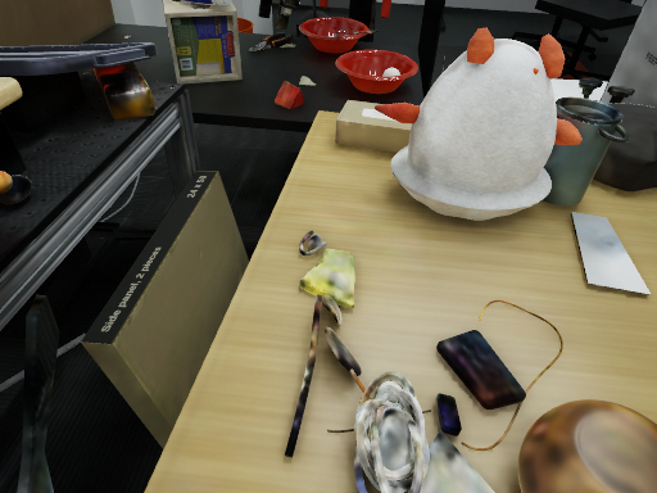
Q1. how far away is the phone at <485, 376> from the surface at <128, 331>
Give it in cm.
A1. 44.0

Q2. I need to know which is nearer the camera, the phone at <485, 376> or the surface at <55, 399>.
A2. phone at <485, 376>

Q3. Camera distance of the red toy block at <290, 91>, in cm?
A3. 89.3

